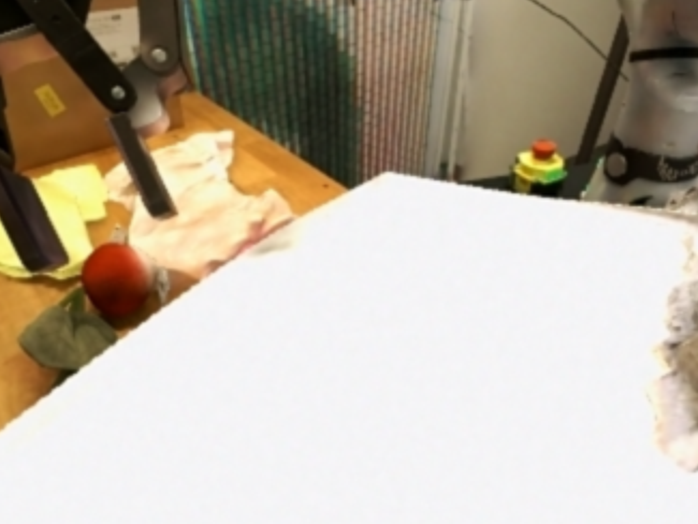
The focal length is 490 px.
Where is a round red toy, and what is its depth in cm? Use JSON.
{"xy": [112, 284], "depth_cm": 52.4}
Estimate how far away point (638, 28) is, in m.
0.63
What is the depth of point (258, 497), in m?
0.12
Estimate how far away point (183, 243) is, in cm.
61.6
